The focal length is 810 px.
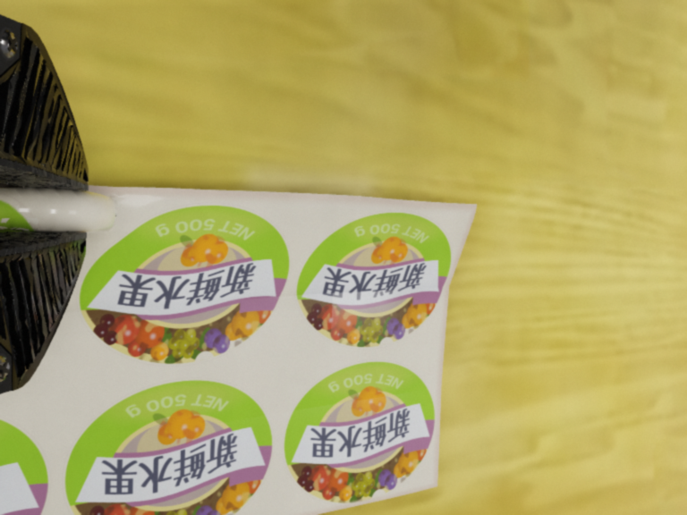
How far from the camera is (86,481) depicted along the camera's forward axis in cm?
22.7

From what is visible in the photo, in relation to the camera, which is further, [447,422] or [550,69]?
[550,69]

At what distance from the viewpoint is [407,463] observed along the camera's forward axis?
11.81 inches

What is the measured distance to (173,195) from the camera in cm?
21.8

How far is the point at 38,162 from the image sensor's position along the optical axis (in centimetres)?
15.8

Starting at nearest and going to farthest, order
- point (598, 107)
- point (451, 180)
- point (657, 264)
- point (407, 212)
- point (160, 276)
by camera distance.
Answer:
point (160, 276)
point (407, 212)
point (451, 180)
point (598, 107)
point (657, 264)

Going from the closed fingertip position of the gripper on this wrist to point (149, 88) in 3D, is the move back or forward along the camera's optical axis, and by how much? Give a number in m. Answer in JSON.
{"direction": "forward", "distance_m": 0.037}

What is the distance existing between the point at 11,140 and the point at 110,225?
58 millimetres

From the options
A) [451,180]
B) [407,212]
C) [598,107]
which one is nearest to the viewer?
[407,212]

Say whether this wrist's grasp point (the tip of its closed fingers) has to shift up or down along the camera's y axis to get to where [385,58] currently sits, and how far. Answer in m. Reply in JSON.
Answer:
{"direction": "up", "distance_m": 0.059}

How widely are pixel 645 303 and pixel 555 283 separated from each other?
71mm

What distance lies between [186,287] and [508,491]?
0.18m

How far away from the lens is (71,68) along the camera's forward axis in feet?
0.72

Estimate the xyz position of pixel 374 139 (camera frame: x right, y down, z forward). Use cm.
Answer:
(1.1, -4.2, 28.6)

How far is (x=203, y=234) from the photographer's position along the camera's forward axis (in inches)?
9.01

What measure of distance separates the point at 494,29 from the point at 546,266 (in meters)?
0.10

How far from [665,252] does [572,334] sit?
0.266ft

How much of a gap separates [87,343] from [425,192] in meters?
0.14

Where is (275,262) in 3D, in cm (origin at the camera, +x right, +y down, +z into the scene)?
(-2.1, 0.2, 25.2)

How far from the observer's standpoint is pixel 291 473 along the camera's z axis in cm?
27.0

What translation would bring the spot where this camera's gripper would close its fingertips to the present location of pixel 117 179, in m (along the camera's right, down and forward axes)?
(0.003, -0.011, 0.032)

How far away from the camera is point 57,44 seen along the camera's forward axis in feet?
0.71

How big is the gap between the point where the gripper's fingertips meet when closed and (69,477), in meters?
0.08

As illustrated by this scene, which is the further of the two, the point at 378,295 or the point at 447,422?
the point at 447,422

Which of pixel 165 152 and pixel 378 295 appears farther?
pixel 378 295

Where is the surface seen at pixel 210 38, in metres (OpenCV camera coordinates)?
(-0.040, -0.066, 0.245)

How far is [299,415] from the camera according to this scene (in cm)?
27.0
